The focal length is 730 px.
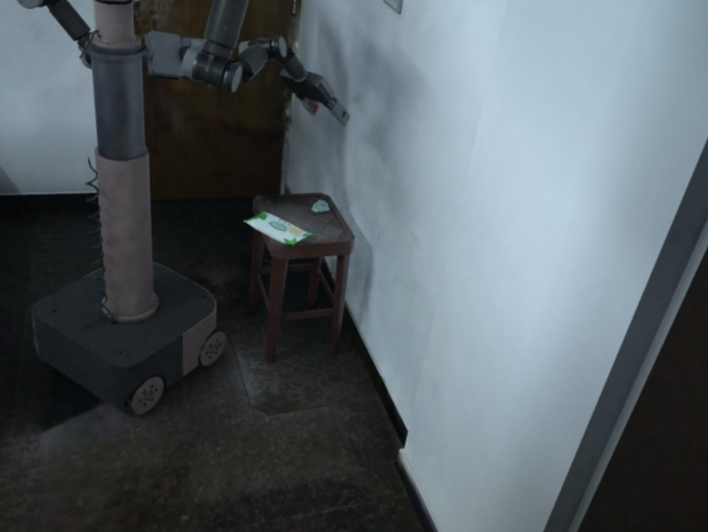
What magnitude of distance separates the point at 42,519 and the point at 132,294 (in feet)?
2.404

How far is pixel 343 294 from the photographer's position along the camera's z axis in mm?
2696

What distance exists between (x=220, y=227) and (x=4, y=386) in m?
1.297

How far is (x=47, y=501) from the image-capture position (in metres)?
2.150

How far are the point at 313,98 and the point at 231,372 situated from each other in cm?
106.3

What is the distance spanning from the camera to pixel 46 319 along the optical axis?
96.36 inches

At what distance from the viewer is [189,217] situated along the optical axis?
11.678ft

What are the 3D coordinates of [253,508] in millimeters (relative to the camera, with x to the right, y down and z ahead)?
(-305, 734, 2212)

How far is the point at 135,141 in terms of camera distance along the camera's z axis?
217.5 cm

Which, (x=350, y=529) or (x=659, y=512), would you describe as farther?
(x=350, y=529)

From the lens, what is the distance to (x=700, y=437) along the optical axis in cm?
122.0

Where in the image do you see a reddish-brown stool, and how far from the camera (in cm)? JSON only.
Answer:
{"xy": [332, 233], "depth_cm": 257.8}

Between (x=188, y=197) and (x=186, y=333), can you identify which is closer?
(x=186, y=333)

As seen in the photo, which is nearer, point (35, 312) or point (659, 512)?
point (659, 512)

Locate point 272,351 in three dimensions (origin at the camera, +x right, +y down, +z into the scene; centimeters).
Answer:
(-30.4, 31.9, 272.6)

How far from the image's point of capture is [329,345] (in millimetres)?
2885

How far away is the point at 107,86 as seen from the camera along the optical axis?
205.6 cm

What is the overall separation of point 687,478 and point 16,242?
2.879 m
